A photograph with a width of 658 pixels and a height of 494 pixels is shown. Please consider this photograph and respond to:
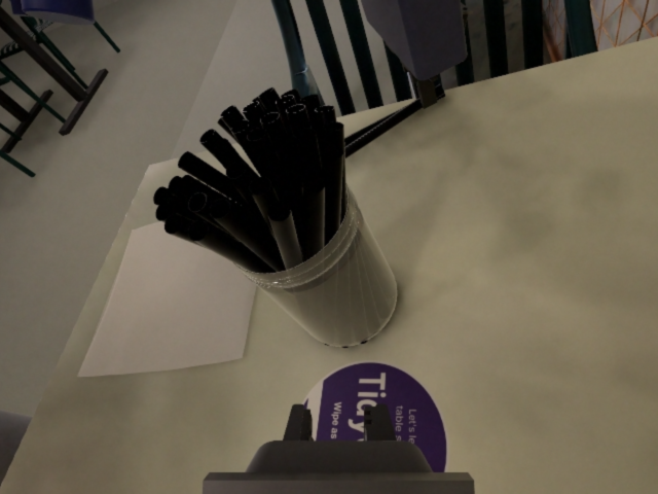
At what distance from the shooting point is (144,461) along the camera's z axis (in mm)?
369

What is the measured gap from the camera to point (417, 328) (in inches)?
13.36

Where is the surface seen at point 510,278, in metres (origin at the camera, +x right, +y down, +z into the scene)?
(0.150, 0.026, 0.333)

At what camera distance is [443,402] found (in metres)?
0.30

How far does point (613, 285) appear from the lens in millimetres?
300

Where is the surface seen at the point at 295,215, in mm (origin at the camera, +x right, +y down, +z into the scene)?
(-21, -20, 256)

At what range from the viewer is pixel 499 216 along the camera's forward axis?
368 mm

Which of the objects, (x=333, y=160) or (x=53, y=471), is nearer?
(x=333, y=160)

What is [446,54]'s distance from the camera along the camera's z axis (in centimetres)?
33.2

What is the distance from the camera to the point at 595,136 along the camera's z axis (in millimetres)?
375

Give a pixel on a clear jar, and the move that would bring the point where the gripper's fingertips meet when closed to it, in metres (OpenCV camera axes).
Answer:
(341, 305), offset (0.006, -0.016, 0.163)

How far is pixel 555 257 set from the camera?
328 mm

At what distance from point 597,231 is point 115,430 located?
1.546ft

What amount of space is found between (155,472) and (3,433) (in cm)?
41.4

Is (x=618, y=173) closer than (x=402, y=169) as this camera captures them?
Yes

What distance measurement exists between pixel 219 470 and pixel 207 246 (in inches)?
8.75

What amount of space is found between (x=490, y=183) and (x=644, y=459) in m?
0.24

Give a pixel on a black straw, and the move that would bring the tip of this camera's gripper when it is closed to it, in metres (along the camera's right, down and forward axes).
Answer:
(285,237), offset (-0.026, -0.062, 0.083)

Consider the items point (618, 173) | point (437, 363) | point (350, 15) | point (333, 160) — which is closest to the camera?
point (333, 160)
